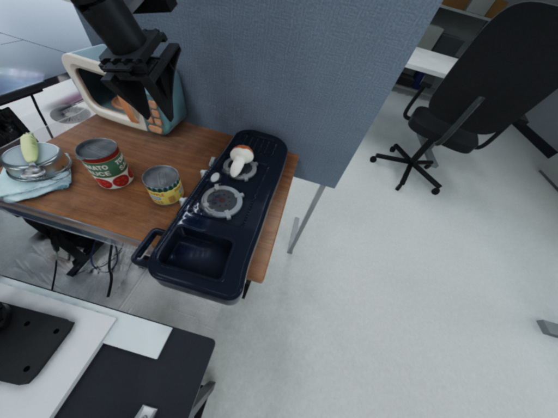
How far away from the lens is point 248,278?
0.375 meters

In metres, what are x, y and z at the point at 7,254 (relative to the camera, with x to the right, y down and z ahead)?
(-1.253, 0.210, 0.909)

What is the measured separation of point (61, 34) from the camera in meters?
0.729

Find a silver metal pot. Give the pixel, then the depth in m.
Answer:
[14,158], 0.379 m

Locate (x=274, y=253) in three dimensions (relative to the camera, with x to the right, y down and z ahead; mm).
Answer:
(-27, 260, 1138)

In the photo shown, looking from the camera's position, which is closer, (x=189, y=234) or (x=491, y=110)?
(x=189, y=234)

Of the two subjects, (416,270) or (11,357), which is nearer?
(11,357)

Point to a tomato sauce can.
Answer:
(97, 154)

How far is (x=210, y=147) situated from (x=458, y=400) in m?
1.454

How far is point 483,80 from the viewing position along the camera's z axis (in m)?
1.085

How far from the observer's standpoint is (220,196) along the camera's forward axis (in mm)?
407

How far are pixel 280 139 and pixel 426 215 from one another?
154.3cm

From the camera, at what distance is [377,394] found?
83.2cm

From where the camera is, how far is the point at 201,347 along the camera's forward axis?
0.973 feet

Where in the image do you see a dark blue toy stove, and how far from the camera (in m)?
(194,237), 0.376 m

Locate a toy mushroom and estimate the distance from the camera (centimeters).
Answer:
(237, 153), 44.3 centimeters

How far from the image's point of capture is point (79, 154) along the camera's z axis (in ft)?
1.221

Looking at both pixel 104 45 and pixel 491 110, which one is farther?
pixel 491 110

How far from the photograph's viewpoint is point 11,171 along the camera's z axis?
375mm

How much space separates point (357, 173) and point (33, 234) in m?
2.097

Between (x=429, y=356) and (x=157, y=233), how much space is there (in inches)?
51.49
